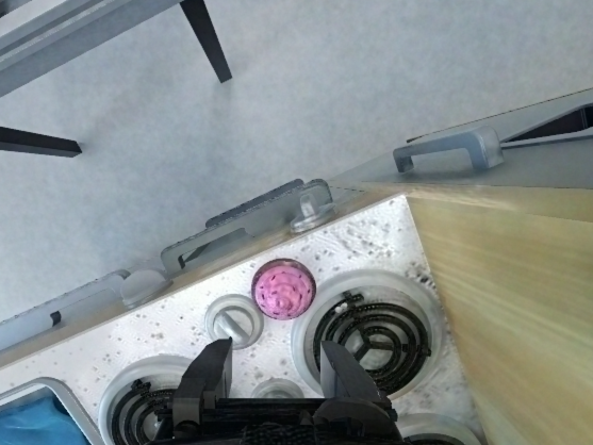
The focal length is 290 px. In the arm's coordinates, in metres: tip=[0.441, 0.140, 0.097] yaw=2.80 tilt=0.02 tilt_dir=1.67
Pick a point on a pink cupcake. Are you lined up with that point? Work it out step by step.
Pink cupcake: pixel (273, 291)
Spot straight below the gripper: (274, 315)
Gap right in the picture ≈ -0.001 m
Gap up in the picture ≈ 0.021 m
Picture right, in the arm's axes = (cos(yaw), sin(yaw)) = (cos(2.80), sin(2.80)) = (-0.942, 0.335)
Picture up, in the arm's axes = (-sin(yaw), cos(yaw)) = (-0.335, -0.942)
Move = gap right × picture right + gap up × picture up = -0.001 × (-0.942, 0.335) + 0.021 × (-0.335, -0.942) = (-0.006, -0.020) m
New position = tip + move = (0.441, 0.140) + (-0.006, -0.020) = (0.435, 0.120) m
Distance to move = √((-0.006)² + (-0.020)²) = 0.021 m
Lined up (within 0.02 m)? 0.021 ≥ 0.02, so no
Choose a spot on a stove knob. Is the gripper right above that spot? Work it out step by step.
Stove knob: pixel (231, 317)
Spot straight below the gripper: (274, 315)
Gap right in the picture ≈ -0.037 m
Gap up in the picture ≈ -0.018 m
Picture right, in the arm's axes = (cos(yaw), sin(yaw)) = (cos(2.80), sin(2.80)) = (-0.942, 0.335)
Picture up, in the arm's axes = (-sin(yaw), cos(yaw)) = (-0.335, -0.942)
Move = gap right × picture right + gap up × picture up = -0.037 × (-0.942, 0.335) + (-0.018) × (-0.335, -0.942) = (0.041, 0.005) m
New position = tip + move = (0.441, 0.140) + (0.041, 0.005) = (0.482, 0.145) m
Distance to move = √(0.041² + 0.005²) = 0.041 m
Lined up (within 0.02 m)? 0.041 ≥ 0.02, so no
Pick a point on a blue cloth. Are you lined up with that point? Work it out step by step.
Blue cloth: pixel (50, 442)
Spot straight below the gripper: (274, 315)
Gap right in the picture ≈ -0.282 m
Gap up in the picture ≈ -0.225 m
Picture right, in the arm's axes = (cos(yaw), sin(yaw)) = (cos(2.80), sin(2.80)) = (-0.942, 0.335)
Picture up, in the arm's axes = (-sin(yaw), cos(yaw)) = (-0.335, -0.942)
Move = gap right × picture right + gap up × picture up = -0.282 × (-0.942, 0.335) + (-0.225) × (-0.335, -0.942) = (0.341, 0.117) m
New position = tip + move = (0.441, 0.140) + (0.341, 0.117) = (0.782, 0.257) m
Distance to move = √(0.341² + 0.117²) = 0.361 m
Lined up (within 0.02 m)? 0.361 ≥ 0.02, so no
